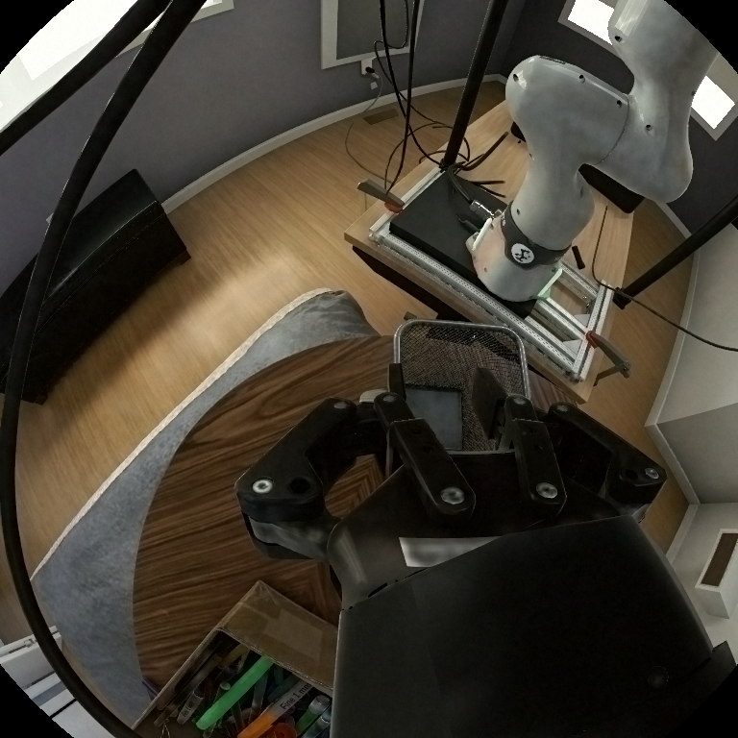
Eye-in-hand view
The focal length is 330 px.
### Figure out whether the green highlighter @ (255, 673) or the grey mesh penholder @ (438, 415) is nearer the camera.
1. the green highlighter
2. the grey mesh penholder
1.

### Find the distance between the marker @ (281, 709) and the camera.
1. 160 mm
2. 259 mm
1.

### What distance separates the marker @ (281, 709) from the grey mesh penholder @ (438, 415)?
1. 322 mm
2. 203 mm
1.

